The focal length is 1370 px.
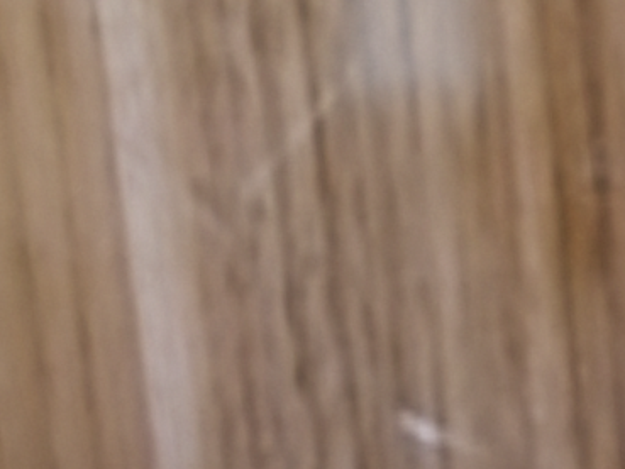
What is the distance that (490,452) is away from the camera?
135mm

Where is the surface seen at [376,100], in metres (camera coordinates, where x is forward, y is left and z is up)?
(0.130, -0.006, 0.013)

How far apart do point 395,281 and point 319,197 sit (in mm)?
11

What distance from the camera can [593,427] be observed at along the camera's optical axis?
132mm

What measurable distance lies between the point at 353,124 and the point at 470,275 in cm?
1.8

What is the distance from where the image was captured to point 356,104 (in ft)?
0.43

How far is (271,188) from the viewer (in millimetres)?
133

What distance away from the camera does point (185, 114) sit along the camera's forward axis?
0.438 ft

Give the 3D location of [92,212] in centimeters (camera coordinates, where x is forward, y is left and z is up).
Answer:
(13.7, 2.2, 0.2)

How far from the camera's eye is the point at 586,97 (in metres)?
0.13

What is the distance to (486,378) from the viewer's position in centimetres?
13.3

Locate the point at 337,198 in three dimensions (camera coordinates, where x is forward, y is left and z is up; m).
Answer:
(0.132, -0.002, 0.003)

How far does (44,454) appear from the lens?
144 millimetres

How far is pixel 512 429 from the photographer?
0.13 meters
